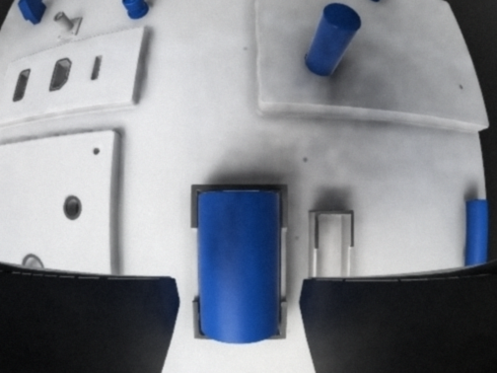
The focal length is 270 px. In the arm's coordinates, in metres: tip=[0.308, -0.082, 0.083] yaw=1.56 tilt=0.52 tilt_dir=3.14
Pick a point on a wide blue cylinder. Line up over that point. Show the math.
Wide blue cylinder: pixel (251, 216)
Where the gripper would land: (239, 282)
Error right in the image ≈ 0.004 m
Error up in the image ≈ 0.023 m
Image right, in the arm's axes = (cos(yaw), sin(yaw)) = (cos(1.56), sin(1.56)) = (0.011, 1.000)
Image up, in the arm's axes = (-sin(yaw), cos(yaw)) = (-1.000, 0.011)
Move = error right * image right + error up * image up = 0.004 * (0.011, 1.000) + 0.023 * (-1.000, 0.011) = (-0.023, 0.004) m
Goal = tip + move = (0.308, -0.082) + (-0.023, 0.004) = (0.285, -0.078) m
Distance to move = sqrt((-0.023)^2 + 0.004^2) = 0.023 m
Already lined up (within 0.02 m)? 0.023 >= 0.02, so no
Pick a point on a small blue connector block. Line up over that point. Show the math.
Small blue connector block: pixel (32, 9)
Where the gripper would land: (239, 282)
Error right in the image ≈ -0.160 m
Error up in the image ≈ 0.172 m
Image right, in the arm's axes = (cos(yaw), sin(yaw)) = (cos(1.56), sin(1.56)) = (0.011, 1.000)
Image up, in the arm's axes = (-sin(yaw), cos(yaw)) = (-1.000, 0.011)
Move = error right * image right + error up * image up = -0.160 * (0.011, 1.000) + 0.172 * (-1.000, 0.011) = (-0.174, -0.158) m
Goal = tip + move = (0.308, -0.082) + (-0.174, -0.158) = (0.134, -0.240) m
Distance to move = sqrt((-0.174)^2 + (-0.158)^2) = 0.235 m
Already lined up (within 0.02 m)? 0.235 >= 0.02, so no
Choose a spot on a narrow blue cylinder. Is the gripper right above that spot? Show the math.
Narrow blue cylinder: pixel (480, 219)
Where the gripper would land: (239, 282)
Error right in the image ≈ 0.137 m
Error up in the image ≈ 0.018 m
Image right, in the arm's axes = (cos(yaw), sin(yaw)) = (cos(1.56), sin(1.56)) = (0.011, 1.000)
Image up, in the arm's axes = (-sin(yaw), cos(yaw)) = (-1.000, 0.011)
Move = error right * image right + error up * image up = 0.137 * (0.011, 1.000) + 0.018 * (-1.000, 0.011) = (-0.016, 0.137) m
Goal = tip + move = (0.308, -0.082) + (-0.016, 0.137) = (0.292, 0.055) m
Distance to move = sqrt((-0.016)^2 + 0.137^2) = 0.138 m
Lined up (within 0.02 m)? 0.138 >= 0.02, so no
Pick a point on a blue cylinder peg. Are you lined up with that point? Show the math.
Blue cylinder peg: pixel (338, 31)
Where the gripper would land: (239, 282)
Error right in the image ≈ 0.037 m
Error up in the image ≈ 0.091 m
Image right, in the arm's axes = (cos(yaw), sin(yaw)) = (cos(1.56), sin(1.56)) = (0.011, 1.000)
Image up, in the arm's axes = (-sin(yaw), cos(yaw)) = (-1.000, 0.011)
Move = error right * image right + error up * image up = 0.037 * (0.011, 1.000) + 0.091 * (-1.000, 0.011) = (-0.091, 0.038) m
Goal = tip + move = (0.308, -0.082) + (-0.091, 0.038) = (0.217, -0.044) m
Distance to move = sqrt((-0.091)^2 + 0.038^2) = 0.099 m
Lined up (within 0.02 m)? 0.099 >= 0.02, so no
